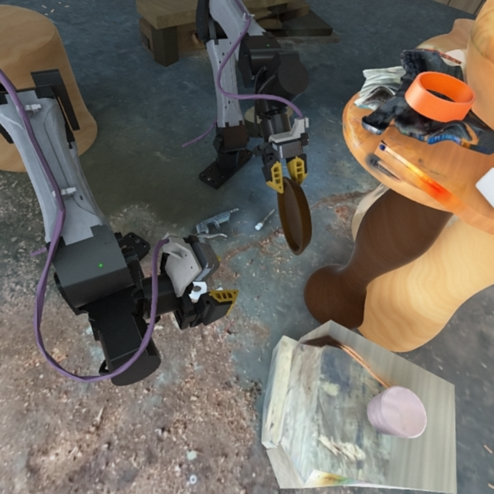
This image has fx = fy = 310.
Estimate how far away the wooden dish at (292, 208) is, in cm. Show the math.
True span ≈ 14.6 cm
Edge pixels: (288, 177), (301, 253)
Apparent span = √((301 − 288)² + (253 − 177)²) = 77 px
Depth = focal length × true span / apparent span = 310 × 14.6 / 77 = 58.8 cm
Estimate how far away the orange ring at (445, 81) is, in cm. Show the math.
True span ≈ 6.3 cm
Edge pixels: (412, 83), (468, 111)
Apparent span = √((468 − 412)² + (111 − 83)²) = 63 px
Depth = focal length × true span / apparent span = 310 × 6.3 / 63 = 31.0 cm
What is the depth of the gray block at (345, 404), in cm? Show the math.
True span ≈ 29.4 cm
Edge pixels: (264, 402), (455, 408)
Apparent span = √((455 − 264)² + (408 − 402)²) = 191 px
Depth = focal length × true span / apparent span = 310 × 29.4 / 191 = 47.7 cm
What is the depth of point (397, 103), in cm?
34.1
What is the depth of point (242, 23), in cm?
59.0
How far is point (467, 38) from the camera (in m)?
0.810
